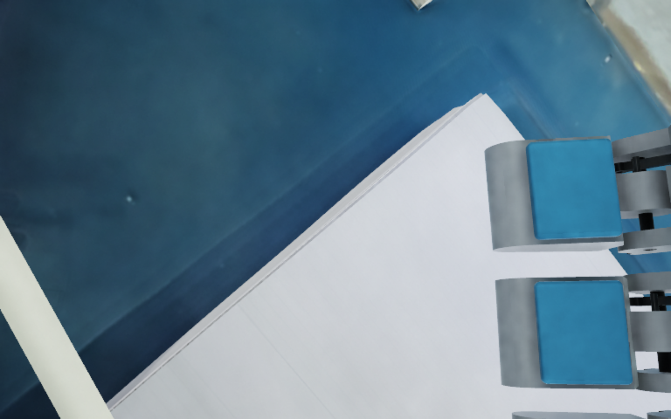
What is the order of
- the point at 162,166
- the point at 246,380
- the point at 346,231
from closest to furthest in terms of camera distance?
the point at 246,380, the point at 346,231, the point at 162,166

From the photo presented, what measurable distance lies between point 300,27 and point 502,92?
8.39 inches

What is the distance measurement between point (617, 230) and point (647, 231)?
1.2cm

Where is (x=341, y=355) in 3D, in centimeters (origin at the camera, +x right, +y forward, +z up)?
(0.4, 37.1, -9.6)

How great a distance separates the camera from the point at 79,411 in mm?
137

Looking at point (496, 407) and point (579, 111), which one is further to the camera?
point (579, 111)

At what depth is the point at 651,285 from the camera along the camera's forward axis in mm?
129

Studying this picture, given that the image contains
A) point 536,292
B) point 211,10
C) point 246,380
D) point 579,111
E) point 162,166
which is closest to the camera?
point 536,292

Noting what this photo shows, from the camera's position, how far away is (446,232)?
41.8cm

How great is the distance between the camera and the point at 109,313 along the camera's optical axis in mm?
404

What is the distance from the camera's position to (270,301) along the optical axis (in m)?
0.365

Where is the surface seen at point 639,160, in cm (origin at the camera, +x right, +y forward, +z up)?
(7.2, 13.4, 1.2)

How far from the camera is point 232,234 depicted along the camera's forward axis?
0.446 metres

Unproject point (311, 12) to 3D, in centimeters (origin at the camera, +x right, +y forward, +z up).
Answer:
(-2.1, 50.7, 17.6)

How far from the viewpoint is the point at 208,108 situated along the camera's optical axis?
457 mm

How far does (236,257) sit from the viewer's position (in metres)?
0.444

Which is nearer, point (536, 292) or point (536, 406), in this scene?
point (536, 292)

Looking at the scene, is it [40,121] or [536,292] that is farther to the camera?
[40,121]

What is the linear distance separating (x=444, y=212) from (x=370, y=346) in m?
0.114

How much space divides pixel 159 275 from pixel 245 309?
0.097m

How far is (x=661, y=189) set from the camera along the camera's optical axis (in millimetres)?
130

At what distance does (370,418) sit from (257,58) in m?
0.299

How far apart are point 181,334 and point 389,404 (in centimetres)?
16.0
